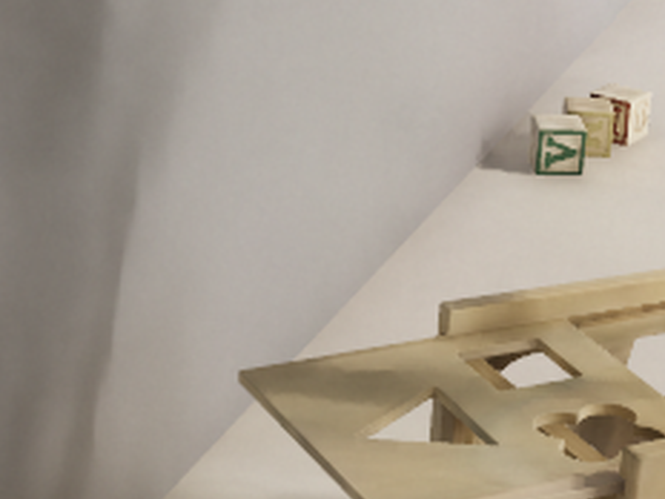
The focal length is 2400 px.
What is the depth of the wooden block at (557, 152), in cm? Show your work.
Actual size ≈ 3.7 cm
Endpoints: (557, 114), (557, 174)
Size in the image = 174 − 114 = 60 px
Depth = focal length × actual size / size in the image = 2400 × 3.7 / 60 = 148.0 cm
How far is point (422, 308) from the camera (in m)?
1.25
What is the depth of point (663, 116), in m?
1.60
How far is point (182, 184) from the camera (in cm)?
99.4
